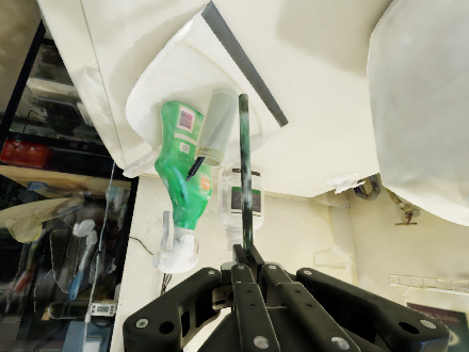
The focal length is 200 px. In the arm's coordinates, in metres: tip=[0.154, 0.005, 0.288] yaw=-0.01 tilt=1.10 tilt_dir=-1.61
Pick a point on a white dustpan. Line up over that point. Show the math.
White dustpan: at (194, 70)
Going straight down, the gripper lands at: (244, 38)
Error right in the picture ≈ -0.059 m
Error up in the picture ≈ -0.043 m
Picture right, in the arm's axes = (cos(yaw), sin(yaw)) = (cos(-0.01), sin(-0.01)) = (1.000, -0.010)
Picture up, in the arm's axes = (-sin(yaw), cos(yaw)) = (0.010, 1.000)
Move = error right × picture right + error up × picture up = -0.059 × (1.000, -0.010) + (-0.043) × (0.010, 1.000) = (-0.059, -0.042) m
Target = tip + move = (0.154, 0.005) + (-0.059, -0.042) = (0.095, -0.037) m
Distance to move = √((-0.059)² + (-0.042)²) = 0.072 m
Already lined up (within 0.02 m)? 0.072 ≥ 0.02, so no
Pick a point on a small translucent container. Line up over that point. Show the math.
Small translucent container: at (221, 113)
Going straight down, the gripper lands at: (244, 38)
Error right in the picture ≈ -0.019 m
Error up in the picture ≈ -0.062 m
Picture right, in the arm's axes = (cos(yaw), sin(yaw)) = (cos(-0.01), sin(-0.01)) = (1.000, -0.010)
Picture up, in the arm's axes = (-sin(yaw), cos(yaw)) = (0.010, 1.000)
Move = error right × picture right + error up × picture up = -0.019 × (1.000, -0.010) + (-0.062) × (0.010, 1.000) = (-0.020, -0.062) m
Target = tip + move = (0.154, 0.005) + (-0.020, -0.062) = (0.134, -0.057) m
Distance to move = √((-0.020)² + (-0.062)²) = 0.065 m
Already lined up (within 0.02 m)? 0.065 ≥ 0.02, so no
